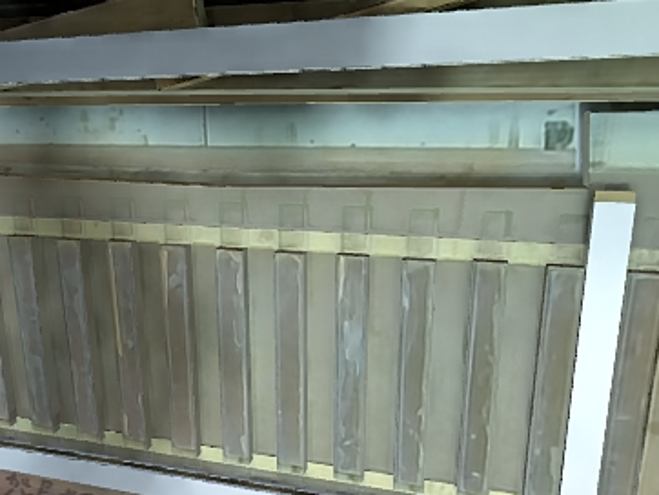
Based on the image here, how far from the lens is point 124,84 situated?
1.158 ft

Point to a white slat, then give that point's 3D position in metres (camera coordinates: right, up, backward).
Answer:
(603, 275), at (0.170, -0.018, -0.359)

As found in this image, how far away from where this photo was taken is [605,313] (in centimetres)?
36.3

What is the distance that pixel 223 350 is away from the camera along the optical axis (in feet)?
1.433

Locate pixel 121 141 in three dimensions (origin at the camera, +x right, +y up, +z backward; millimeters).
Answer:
(-166, 84, -458)

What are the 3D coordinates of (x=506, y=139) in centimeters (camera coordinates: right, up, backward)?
(11.8, 7.2, -38.9)

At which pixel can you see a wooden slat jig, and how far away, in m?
(472, 321), 0.386 m

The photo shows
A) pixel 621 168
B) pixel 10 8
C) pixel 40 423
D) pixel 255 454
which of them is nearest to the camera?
pixel 621 168

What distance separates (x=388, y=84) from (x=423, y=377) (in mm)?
202

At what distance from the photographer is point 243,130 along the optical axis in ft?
1.417

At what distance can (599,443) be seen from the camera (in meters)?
0.380

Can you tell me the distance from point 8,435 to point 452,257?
0.439 metres

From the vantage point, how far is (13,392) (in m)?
0.508

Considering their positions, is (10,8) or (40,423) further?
(40,423)

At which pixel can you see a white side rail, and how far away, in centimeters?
[208, 46], 30.8 centimeters

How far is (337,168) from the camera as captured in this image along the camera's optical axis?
16.55 inches

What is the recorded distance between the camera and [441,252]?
1.281 feet

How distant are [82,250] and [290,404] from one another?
0.205m

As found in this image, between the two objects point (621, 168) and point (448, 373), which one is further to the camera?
point (448, 373)

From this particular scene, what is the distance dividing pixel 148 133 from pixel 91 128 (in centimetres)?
5.1
